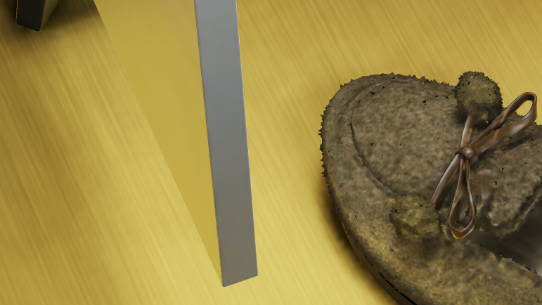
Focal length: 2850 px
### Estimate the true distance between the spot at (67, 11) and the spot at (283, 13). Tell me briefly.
Best guess: 0.10 metres.

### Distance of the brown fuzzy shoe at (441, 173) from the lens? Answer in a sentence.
The depth is 1.23 metres.

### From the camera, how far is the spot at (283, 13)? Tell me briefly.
Roughly 1.37 metres from the viewpoint.

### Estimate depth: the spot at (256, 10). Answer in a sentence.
It's roughly 1.37 metres from the lens.

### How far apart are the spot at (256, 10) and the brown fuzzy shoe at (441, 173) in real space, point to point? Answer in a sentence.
My estimate is 0.18 metres.

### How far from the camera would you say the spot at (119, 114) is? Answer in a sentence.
I'd estimate 1.34 metres.

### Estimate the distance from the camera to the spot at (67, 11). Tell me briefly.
About 1.38 metres.

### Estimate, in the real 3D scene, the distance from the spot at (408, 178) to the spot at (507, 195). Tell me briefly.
About 0.06 metres.

